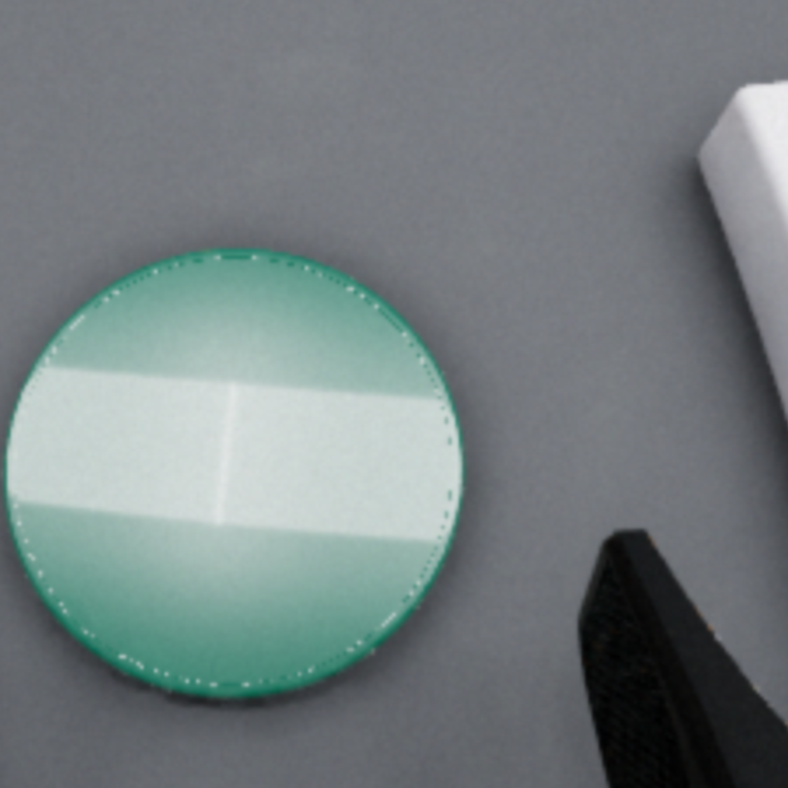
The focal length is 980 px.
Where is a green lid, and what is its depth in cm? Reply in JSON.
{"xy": [187, 488], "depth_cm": 17.6}
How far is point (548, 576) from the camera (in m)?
0.177
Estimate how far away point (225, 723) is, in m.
0.168
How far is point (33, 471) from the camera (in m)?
0.177
